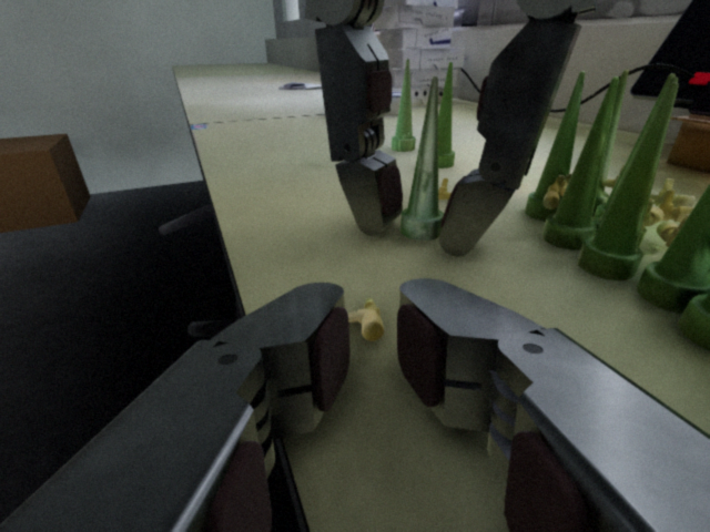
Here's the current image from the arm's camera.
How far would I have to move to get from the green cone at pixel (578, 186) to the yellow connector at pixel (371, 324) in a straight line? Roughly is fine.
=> 16 centimeters
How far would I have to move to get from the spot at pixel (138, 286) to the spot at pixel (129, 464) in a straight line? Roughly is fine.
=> 171 centimeters
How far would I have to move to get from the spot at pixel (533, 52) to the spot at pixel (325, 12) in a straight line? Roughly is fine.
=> 11 centimeters
